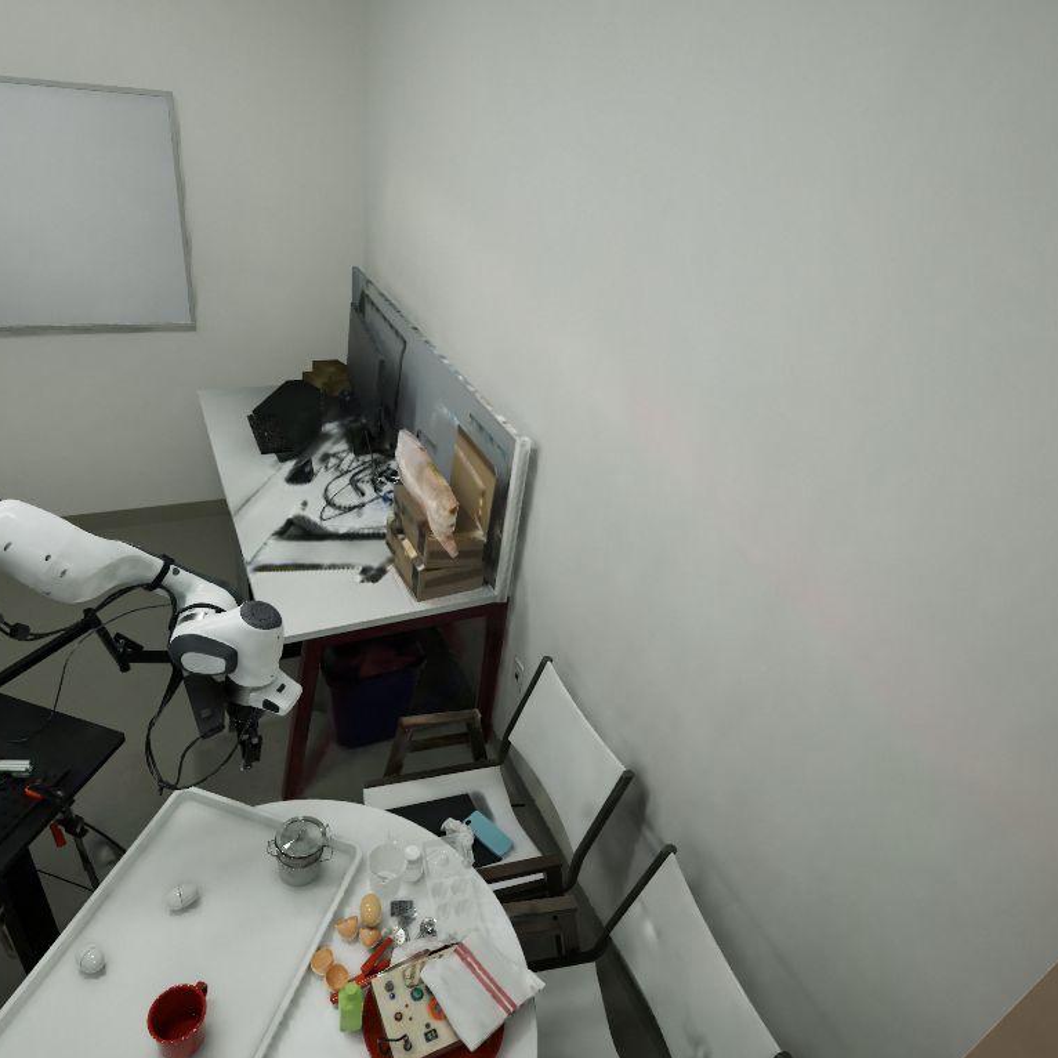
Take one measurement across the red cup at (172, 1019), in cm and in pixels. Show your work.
Real span ≈ 9.5 cm
Endpoints: (146, 1019), (205, 1021)
Span in the image = √((205 − 146)² + (1021 − 1019)²) = 59 px
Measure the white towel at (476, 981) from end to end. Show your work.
Real span ≈ 16.1 cm
Endpoints: (443, 1012), (506, 955)
Span in the image = √((506 − 443)² + (1012 − 955)²) = 85 px
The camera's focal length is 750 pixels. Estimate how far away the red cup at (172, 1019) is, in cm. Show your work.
Depth = focal length × real span ÷ span in the image = 750 × 9.5 ÷ 59 = 120.8 cm
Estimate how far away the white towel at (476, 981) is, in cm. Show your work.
Depth = focal length × real span ÷ span in the image = 750 × 16.1 ÷ 85 = 142.1 cm
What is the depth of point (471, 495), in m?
2.352
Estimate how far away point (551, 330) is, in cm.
203.0
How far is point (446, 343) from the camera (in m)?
2.732
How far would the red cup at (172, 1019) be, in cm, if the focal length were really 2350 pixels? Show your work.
Depth = focal length × real span ÷ span in the image = 2350 × 9.5 ÷ 59 = 378.4 cm
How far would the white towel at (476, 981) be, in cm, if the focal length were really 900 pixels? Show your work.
Depth = focal length × real span ÷ span in the image = 900 × 16.1 ÷ 85 = 170.5 cm
